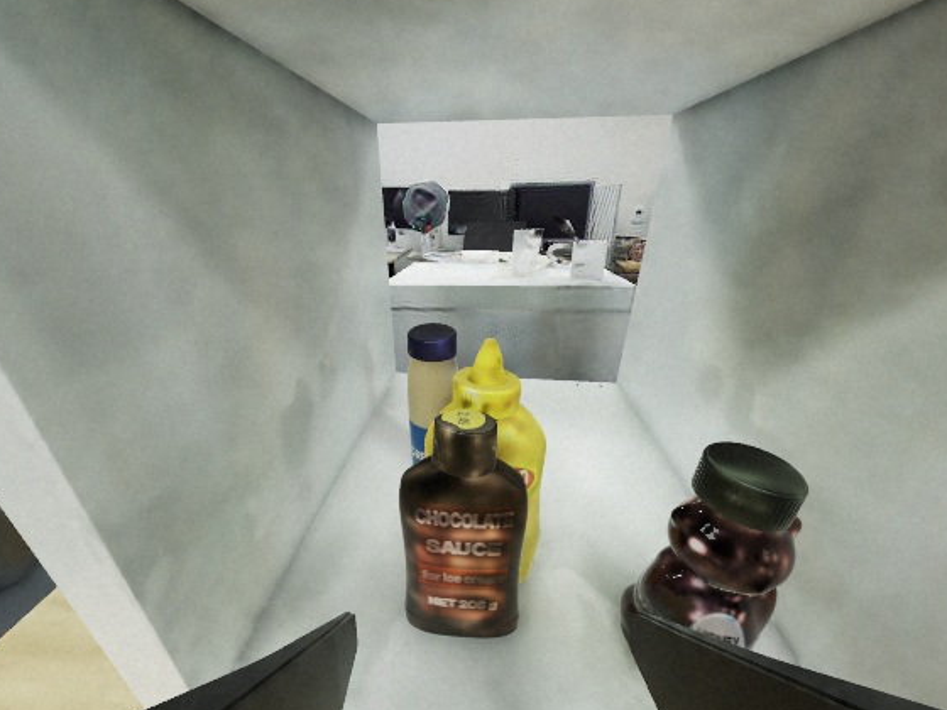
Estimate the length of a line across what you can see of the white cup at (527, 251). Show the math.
Real size ≈ 9.4 cm
Edge pixels: (527, 230), (527, 275)
Apparent size = 275 − 230 = 45 px
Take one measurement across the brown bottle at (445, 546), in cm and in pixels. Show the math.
Real size ≈ 6.5 cm
Edge pixels: (404, 546), (522, 546)
Apparent size = 522 − 404 = 118 px
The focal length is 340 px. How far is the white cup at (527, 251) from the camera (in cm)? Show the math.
Depth = focal length × real size / apparent size = 340 × 9.4 / 45 = 71.0 cm
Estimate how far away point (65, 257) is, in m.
0.12
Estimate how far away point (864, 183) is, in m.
0.18
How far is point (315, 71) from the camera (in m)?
0.24
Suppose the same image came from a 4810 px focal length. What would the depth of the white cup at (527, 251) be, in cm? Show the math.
Depth = focal length × real size / apparent size = 4810 × 9.4 / 45 = 1004.8 cm
